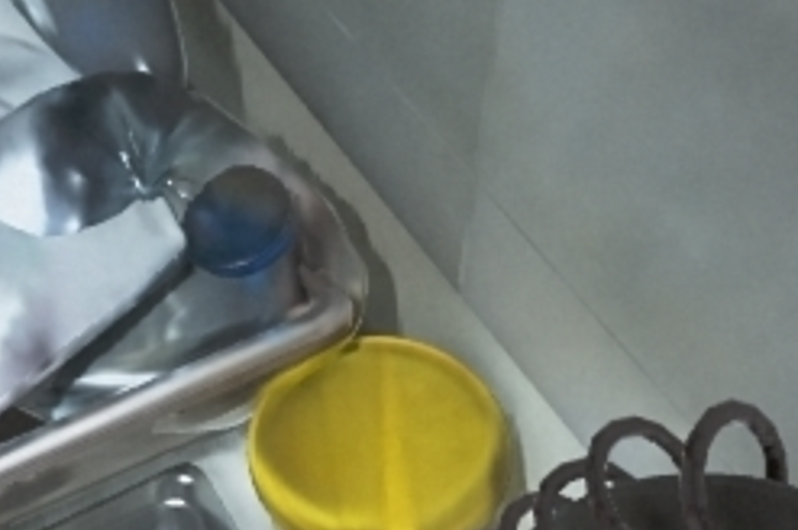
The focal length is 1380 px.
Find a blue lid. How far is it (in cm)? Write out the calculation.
Location: (224, 240)
Opposite edges: (197, 266), (280, 182)
Apparent size = sqrt((280 - 197)^2 + (266 - 182)^2) = 118 px
Physical size: about 5.8 cm
Distance = focal length * physical size / apparent size = 1380 * 5.8 / 118 = 67.8 cm
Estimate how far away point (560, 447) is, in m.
0.653
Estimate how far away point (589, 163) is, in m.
0.545
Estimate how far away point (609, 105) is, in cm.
51.8
